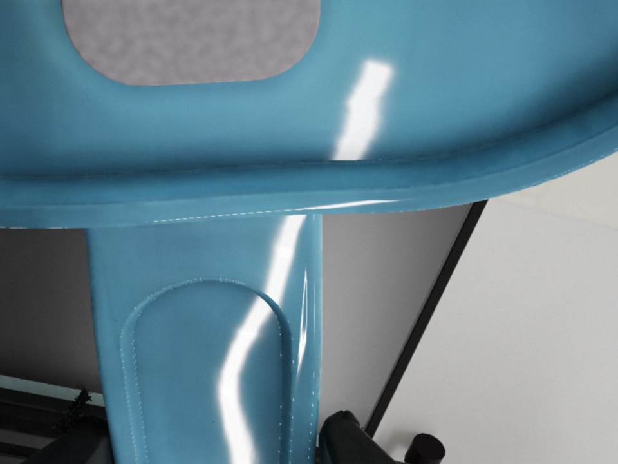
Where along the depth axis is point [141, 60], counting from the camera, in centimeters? 8 centimeters from the camera.
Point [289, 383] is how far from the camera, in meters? Looks like 0.10 meters.
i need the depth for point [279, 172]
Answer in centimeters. The depth is 9 centimeters.
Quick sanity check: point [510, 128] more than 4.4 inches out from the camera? No.
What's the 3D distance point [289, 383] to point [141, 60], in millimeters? I get 42 millimeters.
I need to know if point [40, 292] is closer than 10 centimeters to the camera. No.
